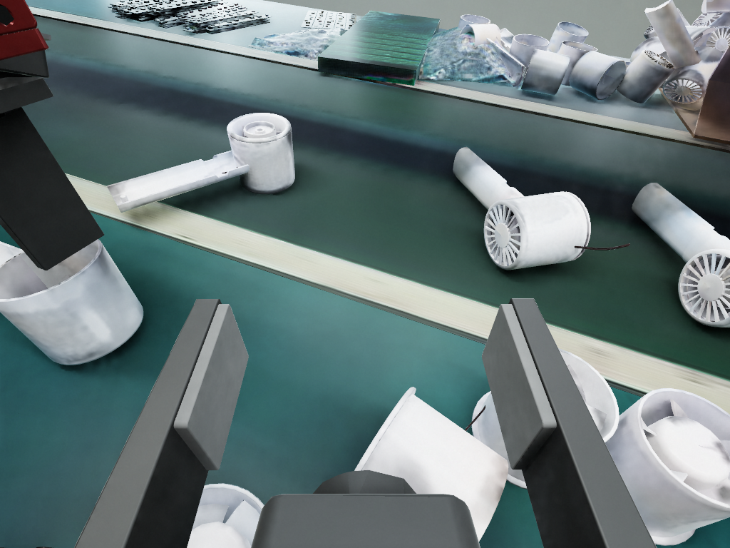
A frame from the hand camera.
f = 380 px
Measure the straight-line distance from the circuit board strip at (x=231, y=6) to the white fan housing at (x=542, y=232). Tell me briefly. Straight line: 867 millimetres.
Next, the distance between the spot at pixel (x=452, y=104) and the spot at pixel (x=88, y=289). Answer in a sentence. The distance is about 521 millimetres.
What distance is the spot at pixel (x=59, y=78) from the camera at? Answer in a sentence. I'd estimate 543 millimetres.
Depth reading at the spot at pixel (x=99, y=405)? Tell me briefly. Maybe 211 millimetres.
What's the distance to the circuit board strip at (x=231, y=6) from the camera position? Answer in a sentence. Its depth is about 809 millimetres.
What's the distance to the spot at pixel (x=154, y=433) from the camera position? Tell me briefly. Around 80 millimetres.
What's the depth of the white fan housing at (x=542, y=232) in this frame? Answer in a sentence. Its depth is about 275 millimetres.
